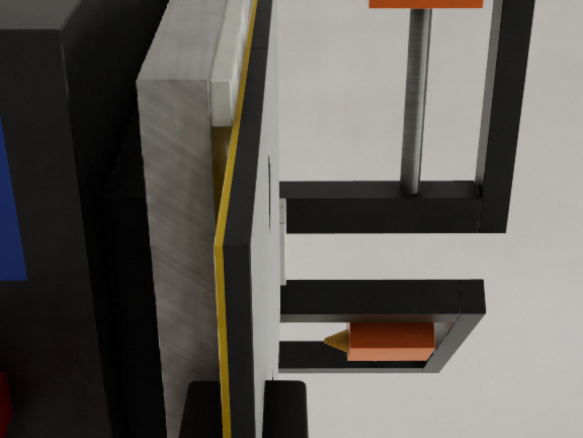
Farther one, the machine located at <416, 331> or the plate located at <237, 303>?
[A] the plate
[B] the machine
[B] the machine
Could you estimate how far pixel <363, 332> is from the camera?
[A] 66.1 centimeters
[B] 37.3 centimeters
[B] 37.3 centimeters
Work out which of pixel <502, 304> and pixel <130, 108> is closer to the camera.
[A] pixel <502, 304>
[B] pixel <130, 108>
[B] pixel <130, 108>
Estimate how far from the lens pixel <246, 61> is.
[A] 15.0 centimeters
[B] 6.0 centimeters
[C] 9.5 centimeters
[A] 15.0 centimeters
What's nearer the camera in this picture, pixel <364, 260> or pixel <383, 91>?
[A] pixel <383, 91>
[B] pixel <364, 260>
[A] pixel <383, 91>
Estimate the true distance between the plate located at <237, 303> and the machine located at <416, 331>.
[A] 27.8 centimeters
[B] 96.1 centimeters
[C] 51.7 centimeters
[A] 27.8 centimeters
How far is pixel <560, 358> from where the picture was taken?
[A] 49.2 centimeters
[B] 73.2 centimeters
[B] 73.2 centimeters
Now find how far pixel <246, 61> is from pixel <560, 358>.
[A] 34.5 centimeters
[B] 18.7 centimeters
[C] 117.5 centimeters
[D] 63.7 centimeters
[D] 63.7 centimeters
